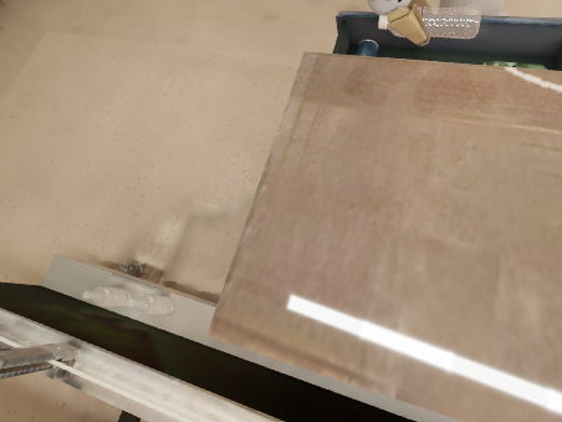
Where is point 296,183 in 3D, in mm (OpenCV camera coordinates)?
(28, -66, 731)

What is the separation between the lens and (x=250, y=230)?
73.5 cm

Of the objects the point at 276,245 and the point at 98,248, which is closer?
the point at 276,245

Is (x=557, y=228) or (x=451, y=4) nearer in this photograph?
(x=557, y=228)

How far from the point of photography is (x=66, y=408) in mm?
1661

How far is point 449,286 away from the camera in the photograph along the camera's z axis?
0.620 metres

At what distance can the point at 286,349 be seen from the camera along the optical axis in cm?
66.9

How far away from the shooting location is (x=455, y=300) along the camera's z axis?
0.614 m

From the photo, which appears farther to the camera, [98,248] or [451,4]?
[98,248]

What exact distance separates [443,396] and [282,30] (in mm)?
1754

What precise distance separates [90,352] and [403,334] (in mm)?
607

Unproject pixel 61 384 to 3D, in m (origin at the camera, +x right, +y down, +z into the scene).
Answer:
(-0.903, 0.664, 1.693)

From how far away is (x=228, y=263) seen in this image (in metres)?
1.612

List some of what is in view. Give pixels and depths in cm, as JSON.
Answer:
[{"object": "clear plastic water bottle", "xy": [455, 16], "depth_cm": 65.9}]

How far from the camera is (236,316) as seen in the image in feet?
2.312

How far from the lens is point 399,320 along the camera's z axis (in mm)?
631

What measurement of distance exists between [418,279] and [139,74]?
6.445ft

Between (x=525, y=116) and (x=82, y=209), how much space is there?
6.245 feet
